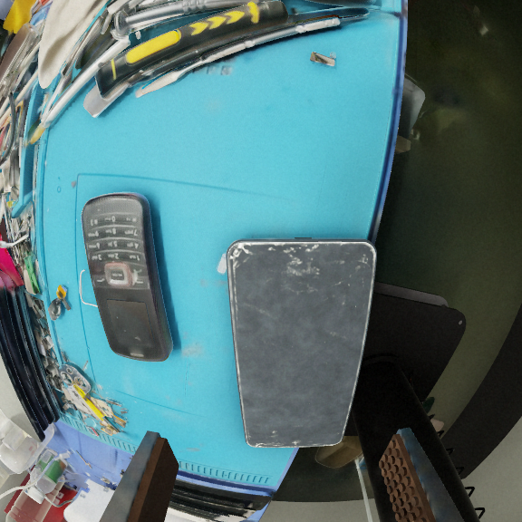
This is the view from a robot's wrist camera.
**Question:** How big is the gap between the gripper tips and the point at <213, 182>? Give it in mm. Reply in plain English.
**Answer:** The point at <213, 182> sits 117 millimeters from the gripper's fingertips.

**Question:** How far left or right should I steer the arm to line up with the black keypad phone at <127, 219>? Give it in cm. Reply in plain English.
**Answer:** Centering the tool tip on the black keypad phone at <127, 219> calls for a sideways translation of 7.6 centimeters left.

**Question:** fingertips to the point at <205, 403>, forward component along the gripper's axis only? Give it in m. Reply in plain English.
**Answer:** Moving straight along its axis, the tool tip reaches the level of the point at <205, 403> after 0.069 meters.

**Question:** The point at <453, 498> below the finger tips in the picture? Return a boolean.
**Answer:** True.

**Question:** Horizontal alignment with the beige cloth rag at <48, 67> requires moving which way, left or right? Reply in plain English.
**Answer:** Relative to the gripper, the beige cloth rag at <48, 67> is on the left.

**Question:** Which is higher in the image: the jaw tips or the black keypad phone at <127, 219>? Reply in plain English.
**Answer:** In the image, the black keypad phone at <127, 219> appears higher than the jaw tips.

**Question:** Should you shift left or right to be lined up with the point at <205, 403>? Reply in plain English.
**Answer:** Relative to the end effector, the point at <205, 403> falls on the left.

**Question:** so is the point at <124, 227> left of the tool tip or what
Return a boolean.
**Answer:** True

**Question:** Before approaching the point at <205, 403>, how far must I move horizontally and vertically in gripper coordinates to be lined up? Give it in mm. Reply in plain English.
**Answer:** To line the gripper up with the point at <205, 403> in its own frame, it should move 51 millimeters left and 62 millimeters down.

